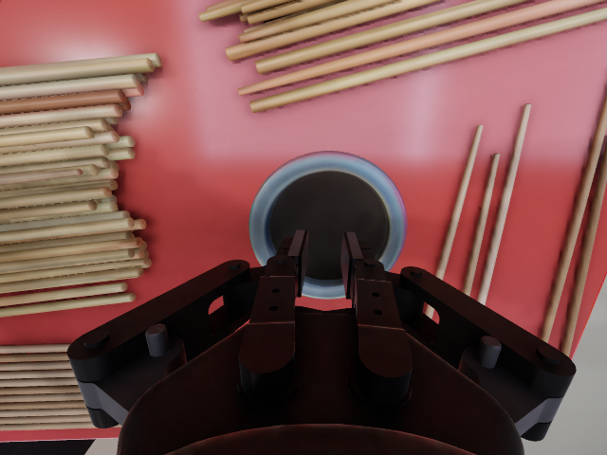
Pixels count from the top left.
Judging by eye, the point at (589,372) is 1178mm from the camera.
When the point at (414,378) and the point at (374,276) are compared by camera distance, the farther is the point at (374,276).
Depth-wise, the point at (336,220) exceeds the point at (487,343) by 146mm.
The wooden chopstick at pixel (456,215) lies at a distance from the point at (374,276) of about 132mm.
The estimated distance from the point at (589,372) to the point at (209,370) is 1900mm.
Measured from the camera, the wooden chopstick at pixel (456,215) is 198mm away.
